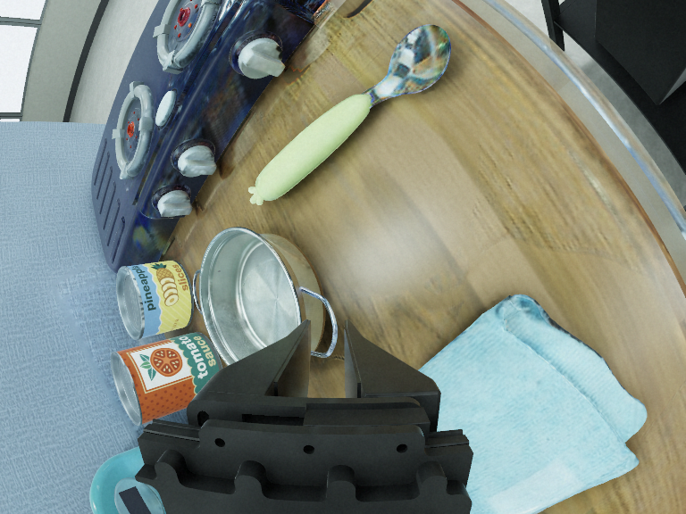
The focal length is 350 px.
<question>Quick one: depth of the silver metal pot located at (252, 265)?
[a] 24.2 centimetres
[b] 44.7 centimetres
[c] 7.1 centimetres
[d] 13.1 centimetres</question>
<answer>a</answer>
<question>What depth would a depth sensor at the camera report for the dark blue toy stove located at (195, 111)?
[a] 36.3 centimetres
[b] 20.5 centimetres</question>
<answer>b</answer>
<question>Estimate the camera's range to the utensil located at (414, 69).
[a] 22.7 centimetres
[b] 33.7 centimetres
[c] 50.0 centimetres
[d] 15.3 centimetres</question>
<answer>d</answer>
<question>Can you tell me whether the spot at (658, 81) or the spot at (446, 160) is closer to the camera?
[a] the spot at (446, 160)
[b] the spot at (658, 81)</question>
<answer>a</answer>
